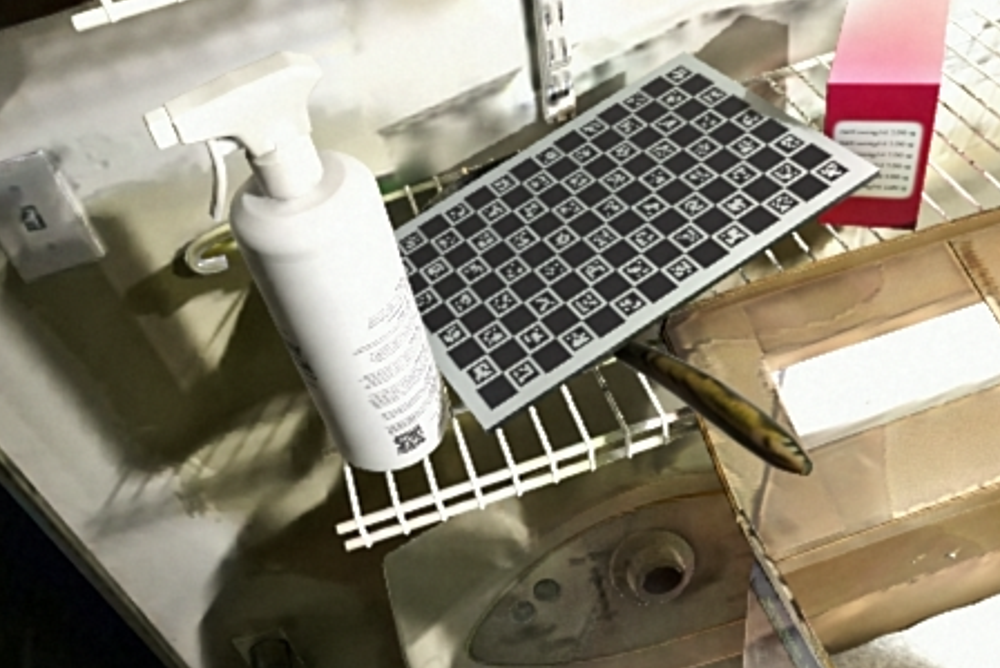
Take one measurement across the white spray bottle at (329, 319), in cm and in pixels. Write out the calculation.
Actual span ≈ 7.6 cm
Endpoints: (283, 337), (410, 289)
Apparent span = √((410 − 283)² + (337 − 289)²) = 136 px
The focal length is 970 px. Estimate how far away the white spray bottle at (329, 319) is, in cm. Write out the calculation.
Depth = focal length × actual span / apparent span = 970 × 7.6 / 136 = 54.2 cm
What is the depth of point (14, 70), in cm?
68.5
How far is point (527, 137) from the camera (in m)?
0.841
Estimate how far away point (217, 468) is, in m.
1.019
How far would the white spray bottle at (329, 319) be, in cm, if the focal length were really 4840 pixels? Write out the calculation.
Depth = focal length × actual span / apparent span = 4840 × 7.6 / 136 = 270.5 cm
